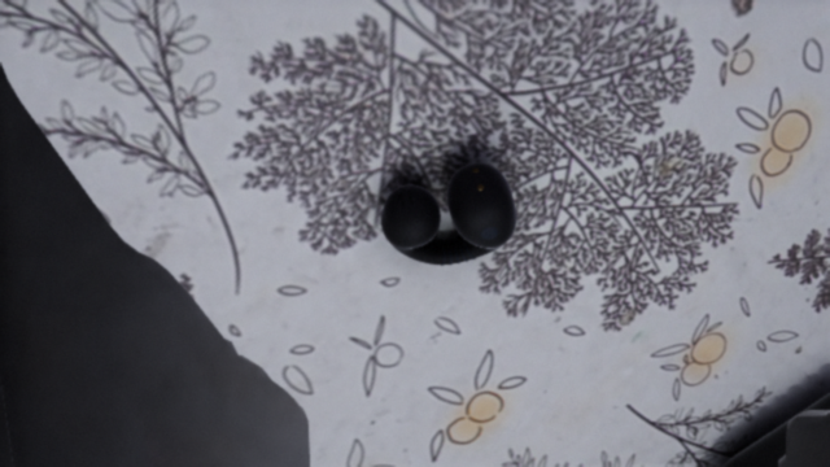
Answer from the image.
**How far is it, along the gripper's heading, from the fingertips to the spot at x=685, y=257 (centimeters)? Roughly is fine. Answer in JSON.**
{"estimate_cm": 13}

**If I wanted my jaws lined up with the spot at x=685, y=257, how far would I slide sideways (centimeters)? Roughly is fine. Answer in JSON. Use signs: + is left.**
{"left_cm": -5}

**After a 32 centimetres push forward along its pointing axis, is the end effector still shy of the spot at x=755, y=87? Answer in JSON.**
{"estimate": false}

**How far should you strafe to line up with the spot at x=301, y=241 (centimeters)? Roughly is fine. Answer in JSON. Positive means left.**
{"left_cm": 4}

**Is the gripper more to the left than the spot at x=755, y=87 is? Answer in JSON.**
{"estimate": true}

